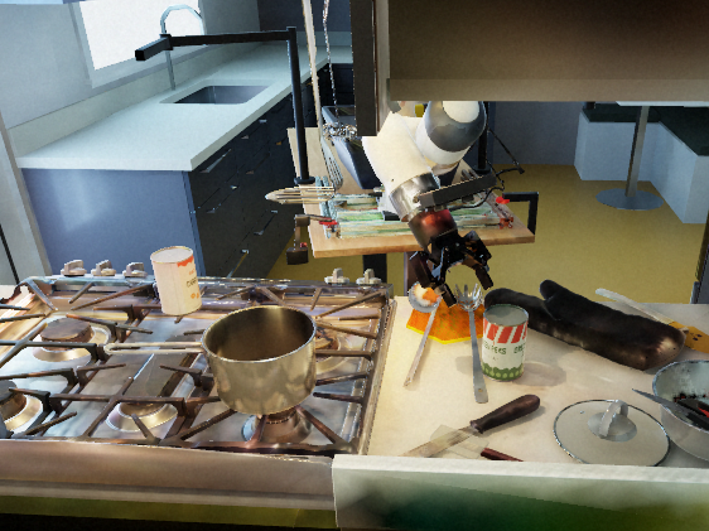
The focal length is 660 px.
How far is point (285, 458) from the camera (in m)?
0.864
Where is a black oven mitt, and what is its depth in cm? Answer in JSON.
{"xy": [553, 319], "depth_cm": 124.2}
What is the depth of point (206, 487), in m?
0.895
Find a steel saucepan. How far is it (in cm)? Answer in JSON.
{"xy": [260, 379], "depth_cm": 93.9}
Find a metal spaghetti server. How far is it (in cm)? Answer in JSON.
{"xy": [464, 297], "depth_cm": 137.0}
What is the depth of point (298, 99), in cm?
192.4
